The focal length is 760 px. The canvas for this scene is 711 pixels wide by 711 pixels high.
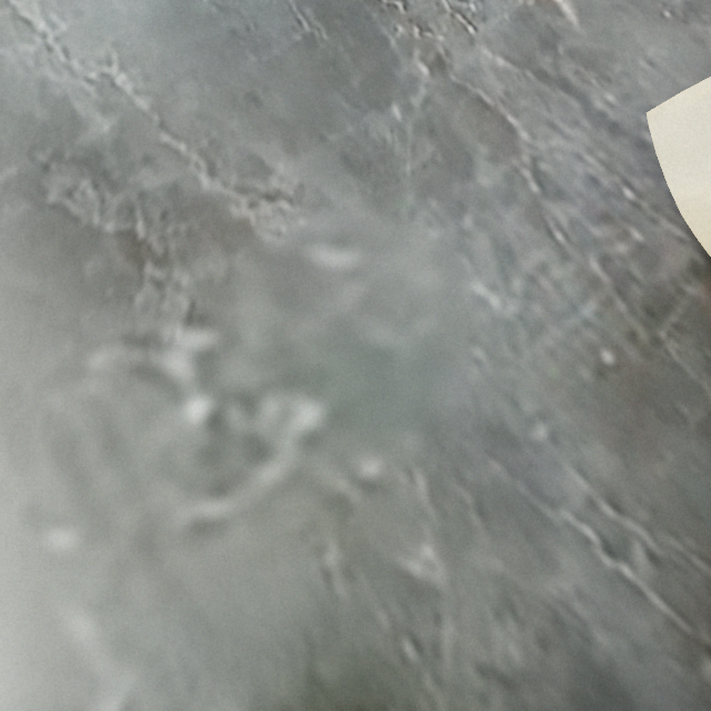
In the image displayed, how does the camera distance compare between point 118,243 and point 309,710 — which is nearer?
point 309,710

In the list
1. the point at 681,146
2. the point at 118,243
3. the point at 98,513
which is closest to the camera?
the point at 681,146

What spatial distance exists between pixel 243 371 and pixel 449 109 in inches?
2.87

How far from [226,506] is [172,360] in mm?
29

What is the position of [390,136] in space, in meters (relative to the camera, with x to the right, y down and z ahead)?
(0.007, -0.046, 0.161)

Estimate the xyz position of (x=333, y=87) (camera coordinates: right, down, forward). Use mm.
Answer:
(-5, -58, 166)

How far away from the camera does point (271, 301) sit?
146 mm

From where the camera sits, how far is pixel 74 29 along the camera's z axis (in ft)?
0.559

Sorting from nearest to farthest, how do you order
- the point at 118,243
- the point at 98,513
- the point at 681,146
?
the point at 681,146
the point at 98,513
the point at 118,243

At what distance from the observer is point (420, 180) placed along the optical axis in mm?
157

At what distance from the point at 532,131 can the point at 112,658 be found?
12.9 centimetres

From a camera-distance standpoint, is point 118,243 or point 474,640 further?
point 118,243

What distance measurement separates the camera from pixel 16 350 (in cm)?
14.1

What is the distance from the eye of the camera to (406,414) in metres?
0.137

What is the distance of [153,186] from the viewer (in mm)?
155

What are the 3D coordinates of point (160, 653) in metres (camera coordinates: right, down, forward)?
(-0.031, 0.047, 0.121)

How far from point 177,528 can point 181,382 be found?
0.026 meters

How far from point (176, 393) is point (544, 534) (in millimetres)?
69

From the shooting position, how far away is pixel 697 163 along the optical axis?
10.4cm

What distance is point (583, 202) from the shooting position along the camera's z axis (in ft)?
0.510

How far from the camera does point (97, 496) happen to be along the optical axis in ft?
0.429

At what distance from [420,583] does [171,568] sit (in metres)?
0.041
